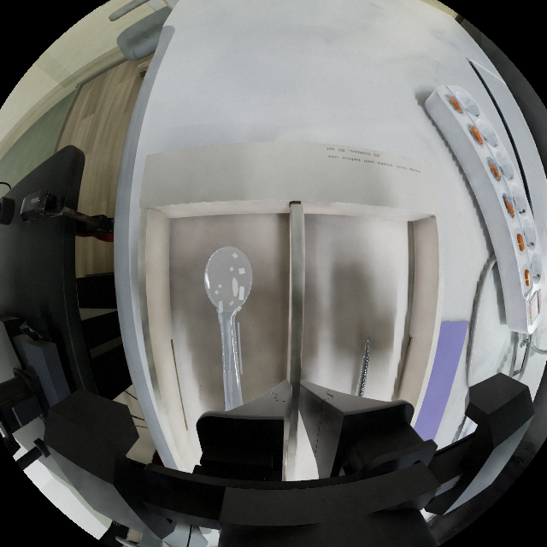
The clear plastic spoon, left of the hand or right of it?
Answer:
Left
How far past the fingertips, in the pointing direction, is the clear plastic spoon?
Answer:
0.5 cm
